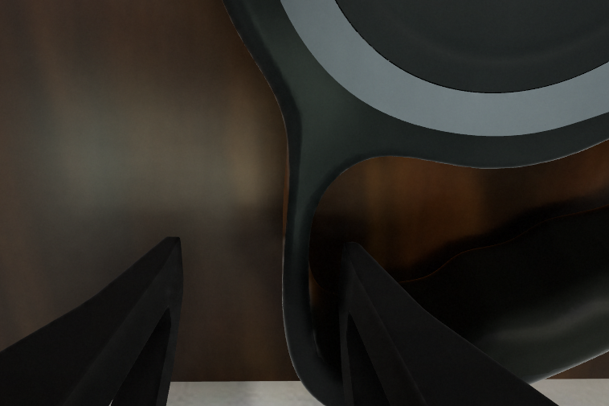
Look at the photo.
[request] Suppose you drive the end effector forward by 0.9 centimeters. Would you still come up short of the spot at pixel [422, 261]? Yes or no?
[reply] yes
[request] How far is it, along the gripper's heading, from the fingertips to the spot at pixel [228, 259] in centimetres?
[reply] 2.1 centimeters
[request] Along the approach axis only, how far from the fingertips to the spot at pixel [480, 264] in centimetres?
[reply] 0.8 centimeters
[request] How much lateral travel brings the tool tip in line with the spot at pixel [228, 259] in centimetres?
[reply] left: 1.0 centimeters
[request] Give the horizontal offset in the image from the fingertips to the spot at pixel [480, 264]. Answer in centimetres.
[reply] right: 5.0 centimeters
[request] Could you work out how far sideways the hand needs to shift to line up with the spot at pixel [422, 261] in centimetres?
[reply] right: 4.1 centimeters
